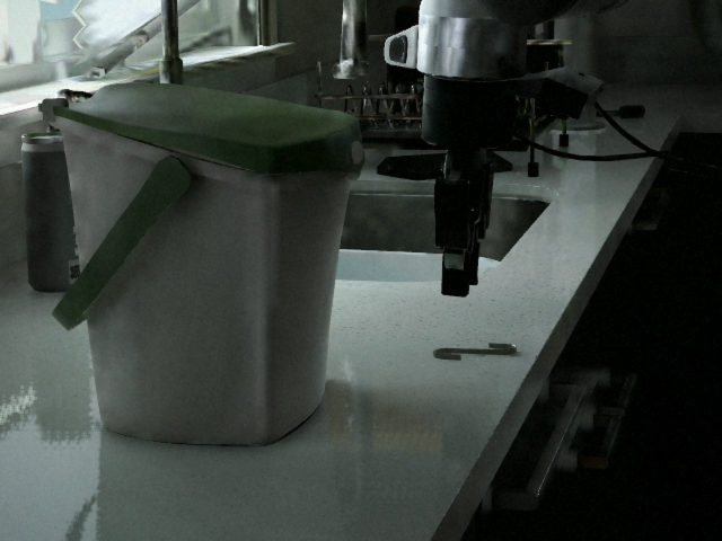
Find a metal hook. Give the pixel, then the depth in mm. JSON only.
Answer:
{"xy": [467, 351], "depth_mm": 1445}

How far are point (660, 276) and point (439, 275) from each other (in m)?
1.16

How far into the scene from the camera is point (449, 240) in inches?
53.44

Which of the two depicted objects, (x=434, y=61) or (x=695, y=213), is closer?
(x=434, y=61)

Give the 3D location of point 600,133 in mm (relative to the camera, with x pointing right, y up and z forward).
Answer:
(414, 237, 2940)

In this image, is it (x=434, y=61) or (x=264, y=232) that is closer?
(x=264, y=232)

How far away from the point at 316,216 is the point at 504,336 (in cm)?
37.1

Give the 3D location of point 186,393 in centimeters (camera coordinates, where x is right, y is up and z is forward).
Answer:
(-12.1, -8.6, 118.4)

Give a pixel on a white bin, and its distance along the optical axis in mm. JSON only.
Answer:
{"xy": [228, 329], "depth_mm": 1159}

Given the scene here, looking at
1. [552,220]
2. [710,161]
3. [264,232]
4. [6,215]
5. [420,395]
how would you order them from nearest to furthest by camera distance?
[264,232] → [420,395] → [6,215] → [552,220] → [710,161]

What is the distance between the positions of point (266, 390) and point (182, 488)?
0.341ft

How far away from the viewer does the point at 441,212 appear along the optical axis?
53.04 inches

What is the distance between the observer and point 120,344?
119.4 centimetres

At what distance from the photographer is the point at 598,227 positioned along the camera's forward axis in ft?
6.69

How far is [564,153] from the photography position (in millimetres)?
1522

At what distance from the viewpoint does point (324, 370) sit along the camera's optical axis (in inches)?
50.66

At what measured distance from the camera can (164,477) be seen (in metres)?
1.13

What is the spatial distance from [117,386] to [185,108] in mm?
209

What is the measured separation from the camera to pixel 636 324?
105.48 inches
